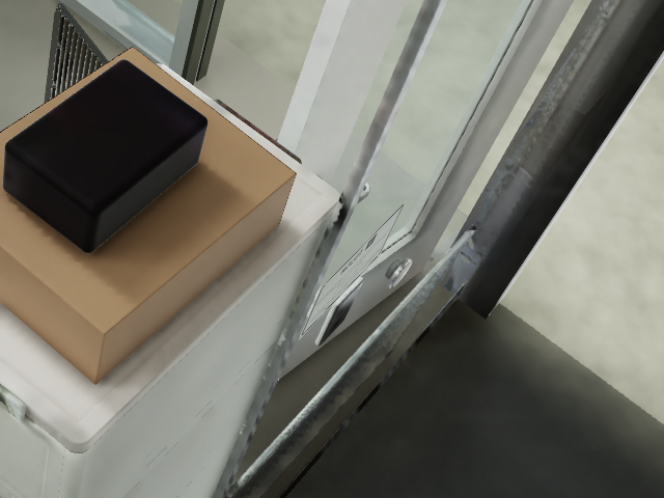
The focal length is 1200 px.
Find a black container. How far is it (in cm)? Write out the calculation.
Pixel: (83, 194)
Endpoints: (32, 212), (172, 93)
Apparent size = sqrt((172 - 32)^2 + (212 - 93)^2) = 184 px
True size ≈ 19.1 cm
Distance from the camera = focal length * true size / apparent size = 1200 * 19.1 / 184 = 124.6 cm
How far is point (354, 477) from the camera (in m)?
3.016
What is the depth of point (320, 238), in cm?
149.3
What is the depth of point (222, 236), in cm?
126.0
